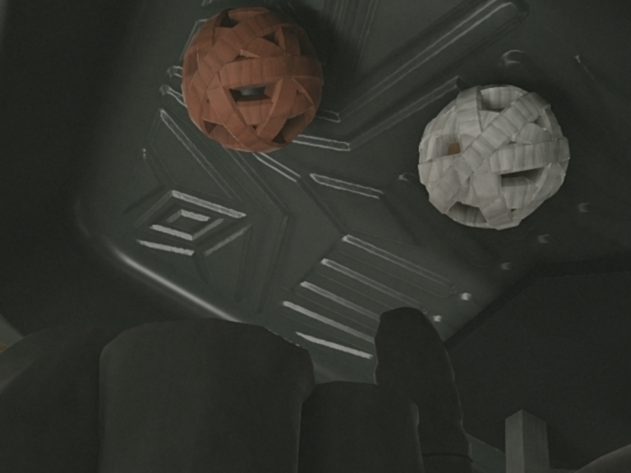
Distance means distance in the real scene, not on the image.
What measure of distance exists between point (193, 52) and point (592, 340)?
180mm

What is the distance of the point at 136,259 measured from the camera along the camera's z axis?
0.265 meters

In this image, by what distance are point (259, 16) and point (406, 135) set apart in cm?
6.6

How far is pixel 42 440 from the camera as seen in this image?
1.76 inches

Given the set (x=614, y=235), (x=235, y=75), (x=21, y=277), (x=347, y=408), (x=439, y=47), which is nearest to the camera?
(x=347, y=408)

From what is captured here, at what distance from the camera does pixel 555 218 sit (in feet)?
0.638

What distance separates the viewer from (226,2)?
6.76 inches

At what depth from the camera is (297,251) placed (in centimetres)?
23.4

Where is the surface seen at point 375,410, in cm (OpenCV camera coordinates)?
(0.7, 1.9, 6.1)

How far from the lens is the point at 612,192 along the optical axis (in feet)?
0.593

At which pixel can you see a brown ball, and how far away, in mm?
(271, 74), 143 mm

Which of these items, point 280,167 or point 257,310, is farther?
point 257,310

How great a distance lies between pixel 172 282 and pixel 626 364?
0.204 metres

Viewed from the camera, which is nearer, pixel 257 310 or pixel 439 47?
pixel 439 47

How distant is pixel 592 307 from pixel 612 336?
0.69 inches

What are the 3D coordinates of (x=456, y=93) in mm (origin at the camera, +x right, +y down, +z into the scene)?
(44, -45, 172)

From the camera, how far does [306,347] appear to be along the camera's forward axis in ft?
0.917

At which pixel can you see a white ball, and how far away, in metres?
[522, 140], 0.139 metres

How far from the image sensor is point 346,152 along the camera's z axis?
19.6 cm
